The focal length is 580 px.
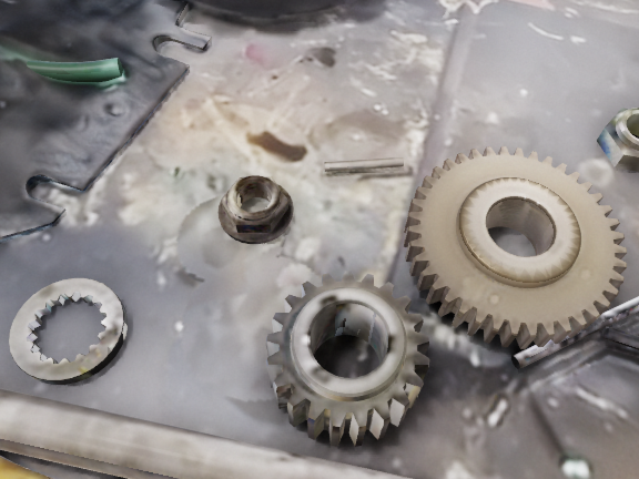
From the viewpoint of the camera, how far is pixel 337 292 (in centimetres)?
13.6

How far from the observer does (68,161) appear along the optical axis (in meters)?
0.18

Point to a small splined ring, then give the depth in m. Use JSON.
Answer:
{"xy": [111, 304], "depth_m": 0.154}

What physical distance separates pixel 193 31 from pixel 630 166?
15.6 centimetres

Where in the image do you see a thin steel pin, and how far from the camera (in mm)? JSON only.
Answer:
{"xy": [523, 358], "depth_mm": 146}

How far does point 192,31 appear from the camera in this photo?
0.21 meters

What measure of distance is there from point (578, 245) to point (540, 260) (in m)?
0.01

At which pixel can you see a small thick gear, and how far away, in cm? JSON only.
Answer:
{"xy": [326, 312], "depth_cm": 13.6}

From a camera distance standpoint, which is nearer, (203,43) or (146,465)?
(146,465)

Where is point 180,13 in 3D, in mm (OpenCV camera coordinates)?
(-50, -81, 212)

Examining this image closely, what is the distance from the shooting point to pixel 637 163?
17.7 centimetres

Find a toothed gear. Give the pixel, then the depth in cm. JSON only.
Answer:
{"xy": [479, 203], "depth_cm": 15.6}

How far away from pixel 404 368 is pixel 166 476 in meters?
0.06

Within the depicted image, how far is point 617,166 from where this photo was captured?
181mm

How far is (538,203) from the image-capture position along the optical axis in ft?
0.51

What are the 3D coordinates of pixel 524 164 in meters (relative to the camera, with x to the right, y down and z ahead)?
(0.060, -0.022, 0.167)

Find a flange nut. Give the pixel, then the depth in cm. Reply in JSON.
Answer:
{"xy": [264, 228], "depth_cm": 16.5}

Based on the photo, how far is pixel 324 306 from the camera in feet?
0.44

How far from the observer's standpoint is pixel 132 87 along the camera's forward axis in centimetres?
19.1

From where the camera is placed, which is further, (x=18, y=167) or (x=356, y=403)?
(x=18, y=167)

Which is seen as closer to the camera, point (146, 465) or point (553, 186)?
point (146, 465)
